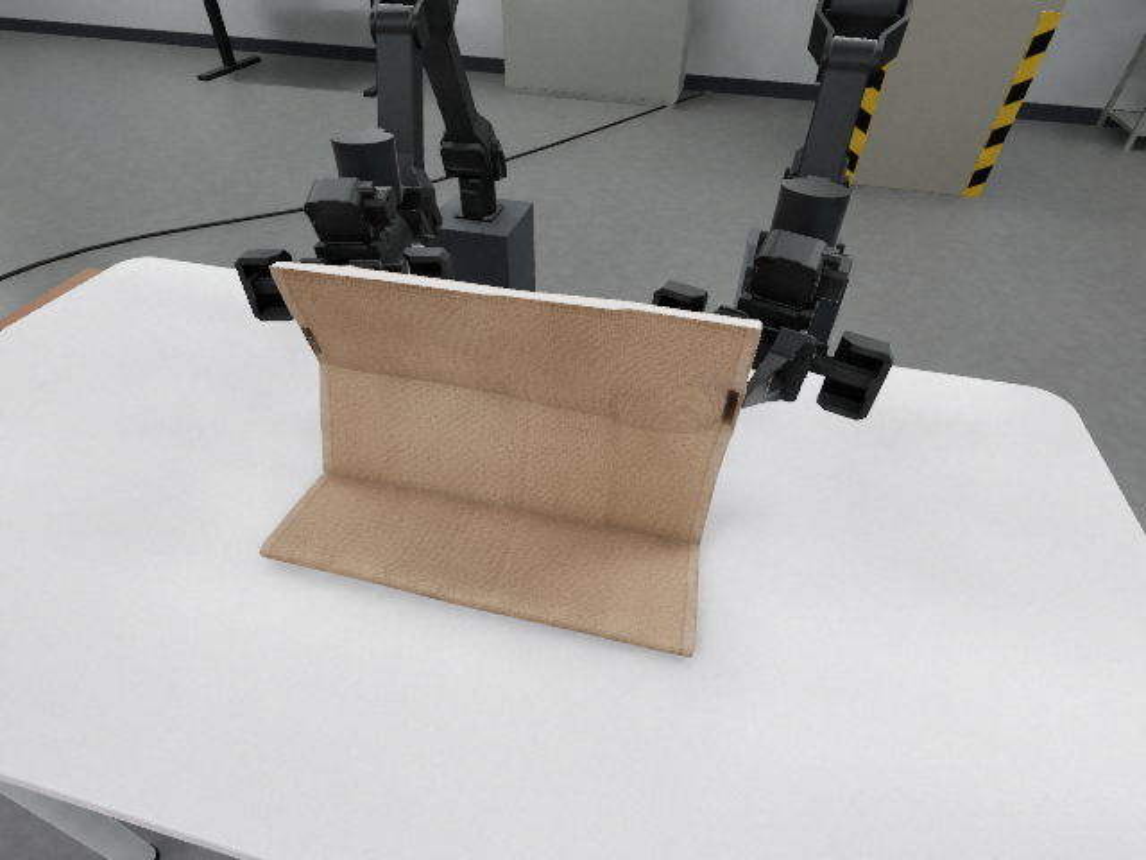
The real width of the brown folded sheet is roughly 0.23m.
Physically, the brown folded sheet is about 0.33m in length.
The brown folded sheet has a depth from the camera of 0.50m.
